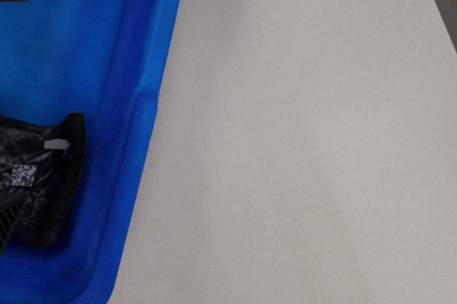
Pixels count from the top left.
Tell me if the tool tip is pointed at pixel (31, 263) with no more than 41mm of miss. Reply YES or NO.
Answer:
NO
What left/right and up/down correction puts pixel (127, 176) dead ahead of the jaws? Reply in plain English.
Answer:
You point straight at pixel (127, 176) after moving 47mm to the right and 39mm down.
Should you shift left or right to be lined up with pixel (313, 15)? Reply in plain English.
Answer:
Relative to my fingers, pixel (313, 15) is on my right.
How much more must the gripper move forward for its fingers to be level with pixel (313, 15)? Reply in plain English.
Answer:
The fingertips would draw level with pixel (313, 15) after a forward move of 168mm.
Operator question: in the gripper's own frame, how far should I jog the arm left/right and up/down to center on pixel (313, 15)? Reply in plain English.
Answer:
To center pixel (313, 15) on the tool axis, the gripper moves 166mm to the right and 68mm up.
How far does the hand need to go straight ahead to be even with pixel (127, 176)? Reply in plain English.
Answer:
Pixel (127, 176) lies ahead of the gripper tips, along the gripper axis, by 21mm.
